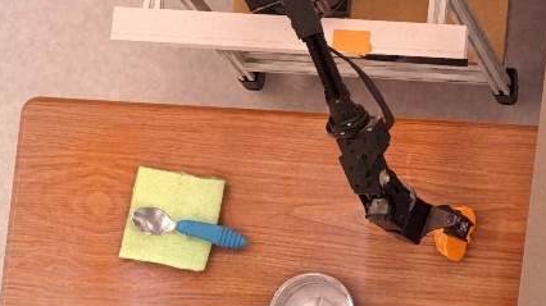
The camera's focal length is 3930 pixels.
(1) does the camera sit more than 2.5 m from the spot at (477, 190)
[a] Yes
[b] No
Solution: a
(2) does the camera sit more than 3 m from the spoon at (151, 225)
[a] Yes
[b] No
Solution: a
(3) does the camera sit more than 3 m from the spot at (391, 142)
[a] Yes
[b] No
Solution: a
(4) does the camera sit more than 3 m from the cloth at (199, 196)
[a] No
[b] Yes
Solution: b
